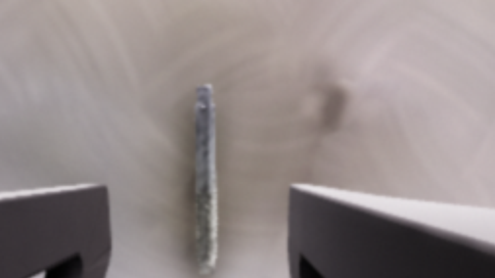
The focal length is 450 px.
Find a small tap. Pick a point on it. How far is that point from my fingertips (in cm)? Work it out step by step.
Where the fingertips would meet: at (199, 219), depth ≈ 8.3 cm
Small tap: at (208, 183), depth ≈ 11.4 cm
Forward = object depth - fingertip depth = 11.4 - 8.3 = 3.1 cm
Right of the fingertips ≈ 0.0 cm
Down from the fingertips ≈ 0.0 cm
Total distance = √(forward² + right² + down²) = √(3.1² + 0.0² + 0.0²) = 3.1 cm
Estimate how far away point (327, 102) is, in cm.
11.7
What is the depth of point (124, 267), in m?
0.125
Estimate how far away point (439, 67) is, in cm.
11.5
